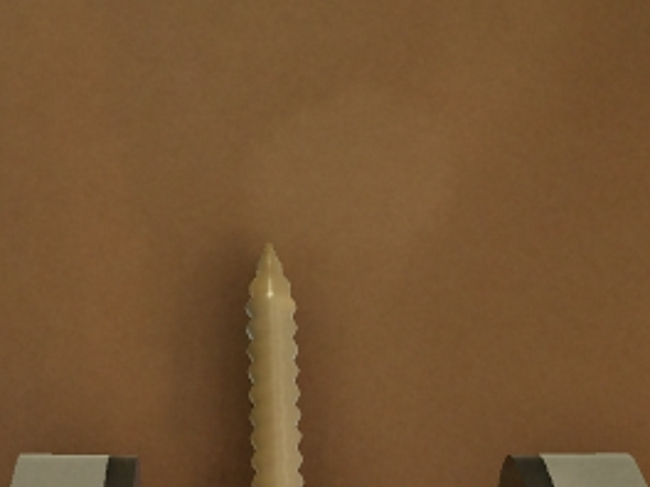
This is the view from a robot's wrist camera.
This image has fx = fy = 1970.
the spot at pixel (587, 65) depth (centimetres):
16
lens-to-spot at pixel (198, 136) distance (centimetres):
15
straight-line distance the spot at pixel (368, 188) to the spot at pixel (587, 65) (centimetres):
2
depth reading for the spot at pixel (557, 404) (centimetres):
15
